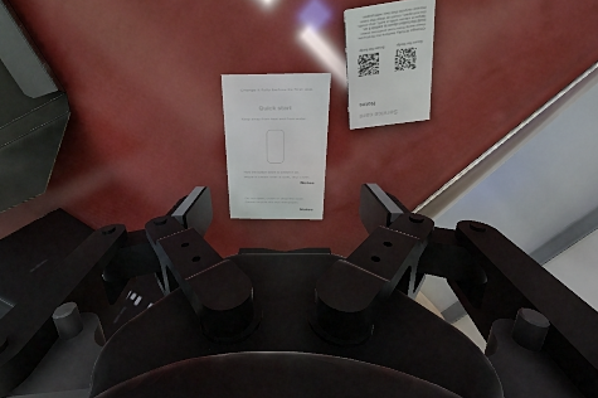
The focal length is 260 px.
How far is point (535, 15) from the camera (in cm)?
15.1
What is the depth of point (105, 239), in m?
0.095
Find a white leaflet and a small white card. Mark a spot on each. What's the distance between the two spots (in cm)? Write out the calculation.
White leaflet: at (287, 170), depth: about 18.5 cm
Small white card: at (374, 56), depth: about 15.7 cm
Offset across the image: about 8.7 cm
Depth offset = 18.5 - 15.7 = 2.8 cm
Distance = sqrt(offset across the image^2 + depth offset^2) = sqrt(8.7^2 + 2.8^2) = 9.1 cm
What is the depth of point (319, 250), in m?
0.086
